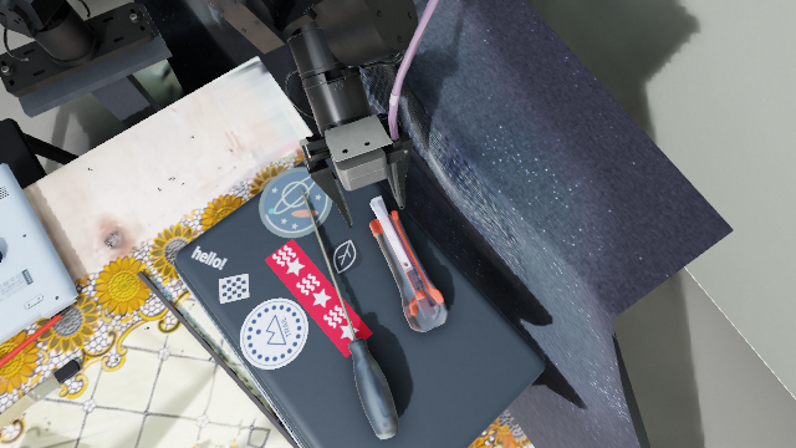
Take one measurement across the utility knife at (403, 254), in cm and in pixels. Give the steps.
Physical span ≈ 16.1 cm
Edge pixels: (380, 196), (432, 328)
Apparent span = sqrt((432 - 380)^2 + (328 - 196)^2) = 142 px
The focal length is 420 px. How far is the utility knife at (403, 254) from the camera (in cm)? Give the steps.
Depth = focal length * physical span / apparent span = 420 * 16.1 / 142 = 47.6 cm
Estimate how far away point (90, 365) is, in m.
0.51
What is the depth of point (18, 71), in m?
0.57
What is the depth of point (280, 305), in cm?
47.5
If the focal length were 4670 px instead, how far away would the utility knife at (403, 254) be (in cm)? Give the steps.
Depth = focal length * physical span / apparent span = 4670 * 16.1 / 142 = 529.5 cm
